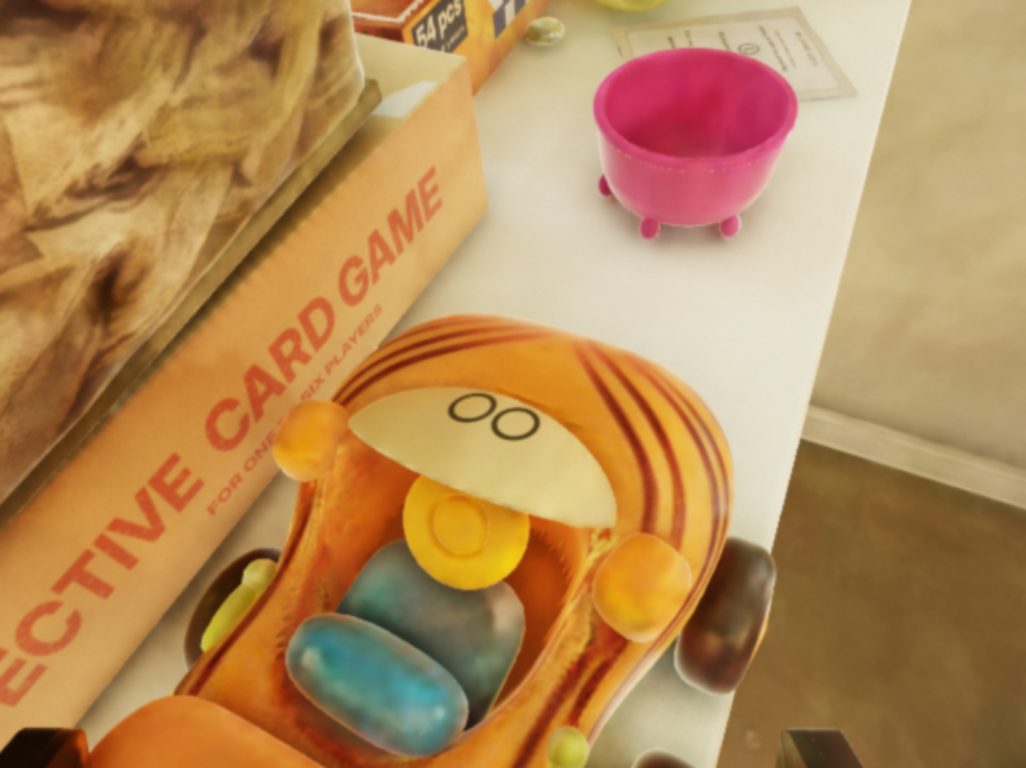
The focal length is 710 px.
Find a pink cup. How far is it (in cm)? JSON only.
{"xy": [715, 116], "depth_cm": 23.6}
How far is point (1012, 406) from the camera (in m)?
1.105
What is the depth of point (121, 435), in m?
0.135
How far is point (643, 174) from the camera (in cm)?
20.1
